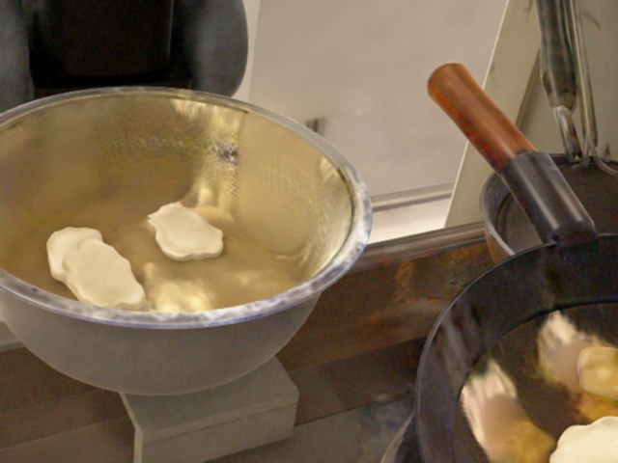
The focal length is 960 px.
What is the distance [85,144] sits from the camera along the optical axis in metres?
0.763

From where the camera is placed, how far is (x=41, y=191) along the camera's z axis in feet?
2.453

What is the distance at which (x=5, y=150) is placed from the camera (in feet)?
2.305

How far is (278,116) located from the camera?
2.528 feet

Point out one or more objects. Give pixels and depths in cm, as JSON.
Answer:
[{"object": "battered slice", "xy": [96, 262], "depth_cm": 69.1}, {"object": "metal utensil", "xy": [550, 60], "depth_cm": 93.6}]

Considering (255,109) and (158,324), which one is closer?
(158,324)

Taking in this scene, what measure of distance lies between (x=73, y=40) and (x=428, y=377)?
508 millimetres

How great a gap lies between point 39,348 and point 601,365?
368mm

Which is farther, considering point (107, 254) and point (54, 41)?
point (54, 41)

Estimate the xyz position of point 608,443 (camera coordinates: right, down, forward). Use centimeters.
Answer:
(18.1, 12.8, 57.8)

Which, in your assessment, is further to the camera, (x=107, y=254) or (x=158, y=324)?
(x=107, y=254)

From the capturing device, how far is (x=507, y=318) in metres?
0.632

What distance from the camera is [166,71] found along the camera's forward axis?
949 mm

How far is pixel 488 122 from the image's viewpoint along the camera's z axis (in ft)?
2.376

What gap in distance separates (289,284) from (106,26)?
322mm

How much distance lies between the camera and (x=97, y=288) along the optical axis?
670mm

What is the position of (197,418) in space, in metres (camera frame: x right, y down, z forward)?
(-0.076, 0.127, 0.649)

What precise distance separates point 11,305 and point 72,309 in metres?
0.076
